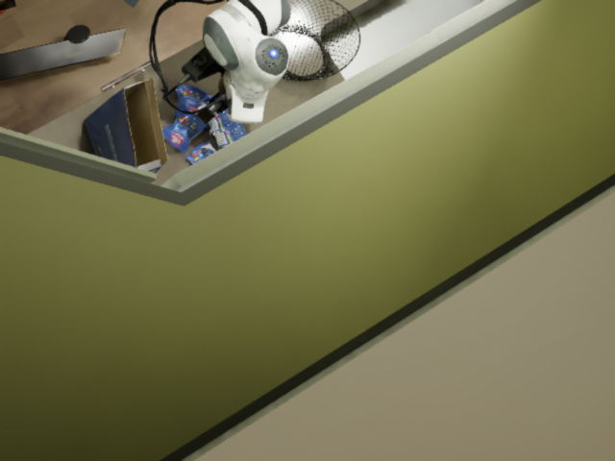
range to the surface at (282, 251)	2.97 metres.
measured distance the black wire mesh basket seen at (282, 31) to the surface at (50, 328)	1.83 metres.
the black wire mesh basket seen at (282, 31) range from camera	4.56 metres.
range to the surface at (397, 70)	3.09 metres.
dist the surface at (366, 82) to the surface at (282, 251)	0.28 metres.
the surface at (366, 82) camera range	3.07 metres.
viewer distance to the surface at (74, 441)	2.81 metres.
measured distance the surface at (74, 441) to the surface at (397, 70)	0.71 metres.
